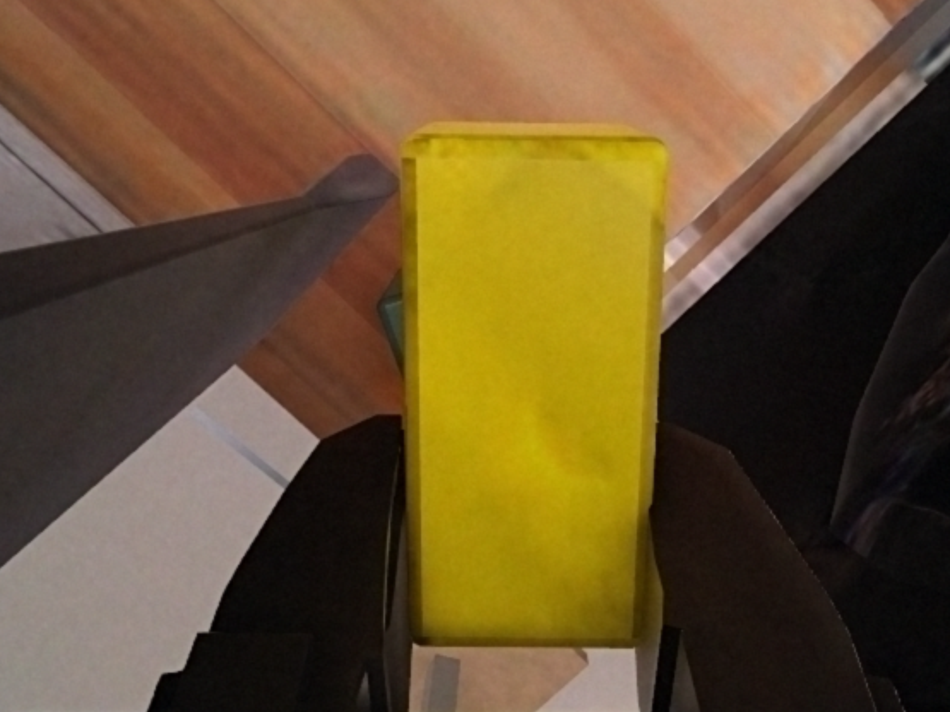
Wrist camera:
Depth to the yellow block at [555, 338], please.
9.9cm
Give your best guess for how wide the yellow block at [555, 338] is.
2.8cm
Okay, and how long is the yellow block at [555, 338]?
6.0cm
